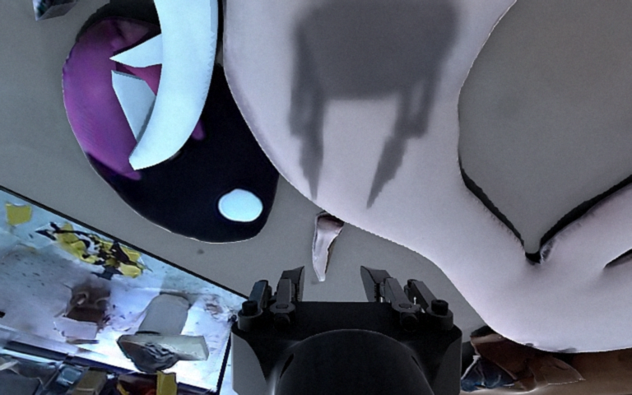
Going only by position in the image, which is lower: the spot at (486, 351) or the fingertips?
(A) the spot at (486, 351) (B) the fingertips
(A) the spot at (486, 351)
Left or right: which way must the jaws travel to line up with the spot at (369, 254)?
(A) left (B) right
(B) right
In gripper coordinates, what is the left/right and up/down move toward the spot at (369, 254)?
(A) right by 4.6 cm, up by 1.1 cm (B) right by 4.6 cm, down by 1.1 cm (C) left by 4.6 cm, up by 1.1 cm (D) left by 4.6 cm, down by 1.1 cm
(B) right by 4.6 cm, down by 1.1 cm
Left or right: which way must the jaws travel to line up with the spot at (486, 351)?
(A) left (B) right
(B) right
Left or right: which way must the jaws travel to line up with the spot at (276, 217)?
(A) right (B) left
(B) left
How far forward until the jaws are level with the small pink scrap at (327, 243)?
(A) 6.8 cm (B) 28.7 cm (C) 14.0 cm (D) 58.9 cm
(A) 6.8 cm
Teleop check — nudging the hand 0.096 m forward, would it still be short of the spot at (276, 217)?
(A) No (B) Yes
(A) No
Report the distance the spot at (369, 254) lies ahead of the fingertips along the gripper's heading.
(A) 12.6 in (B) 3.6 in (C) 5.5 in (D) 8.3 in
(B) 3.6 in
